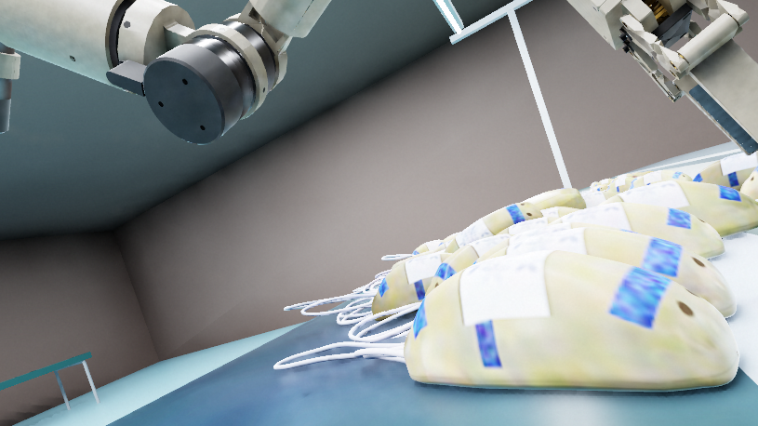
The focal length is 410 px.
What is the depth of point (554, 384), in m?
0.104
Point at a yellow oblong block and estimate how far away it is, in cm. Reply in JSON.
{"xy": [604, 317], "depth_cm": 9.4}
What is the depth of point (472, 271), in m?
0.122
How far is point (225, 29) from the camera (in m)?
0.371
